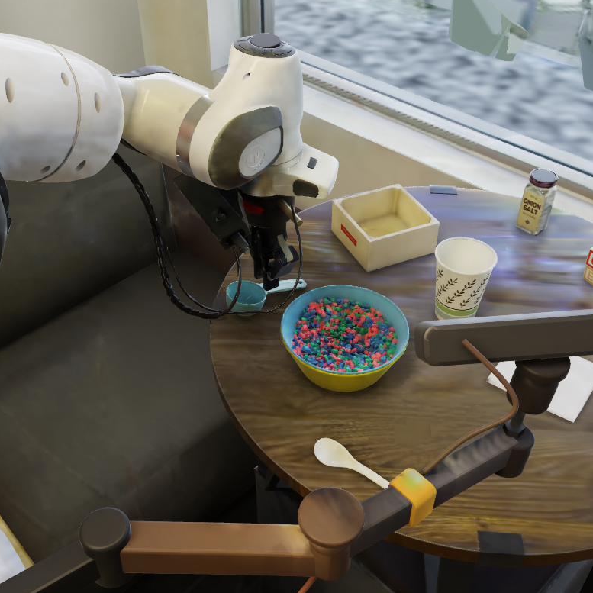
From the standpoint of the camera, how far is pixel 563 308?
46.68 inches

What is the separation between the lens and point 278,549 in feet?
1.69

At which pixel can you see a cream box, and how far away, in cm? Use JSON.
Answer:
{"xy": [389, 238], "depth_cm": 121.9}

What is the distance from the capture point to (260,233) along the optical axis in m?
0.98

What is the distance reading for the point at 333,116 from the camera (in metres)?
2.10

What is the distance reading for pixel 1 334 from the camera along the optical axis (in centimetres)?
195.7

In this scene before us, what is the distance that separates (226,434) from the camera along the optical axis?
185.7cm

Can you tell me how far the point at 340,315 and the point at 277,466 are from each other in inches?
9.76

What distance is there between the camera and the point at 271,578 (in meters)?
1.73

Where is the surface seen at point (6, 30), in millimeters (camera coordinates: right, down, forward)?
(-828, -758, 2150)

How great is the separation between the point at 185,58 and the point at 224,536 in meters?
2.11

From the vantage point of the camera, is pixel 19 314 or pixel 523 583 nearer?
pixel 523 583

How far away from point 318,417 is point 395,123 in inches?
49.43

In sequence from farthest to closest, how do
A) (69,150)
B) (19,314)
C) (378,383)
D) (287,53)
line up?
(19,314) → (378,383) → (287,53) → (69,150)

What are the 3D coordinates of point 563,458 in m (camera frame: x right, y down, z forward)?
(0.336, 0.203, 0.969)

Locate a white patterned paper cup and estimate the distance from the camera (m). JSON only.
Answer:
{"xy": [461, 283], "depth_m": 1.083}

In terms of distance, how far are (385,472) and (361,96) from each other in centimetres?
140.0

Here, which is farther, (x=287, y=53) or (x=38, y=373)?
(x=38, y=373)

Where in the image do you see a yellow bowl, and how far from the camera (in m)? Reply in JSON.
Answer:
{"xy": [340, 381], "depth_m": 1.000}

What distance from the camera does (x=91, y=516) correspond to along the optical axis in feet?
1.69
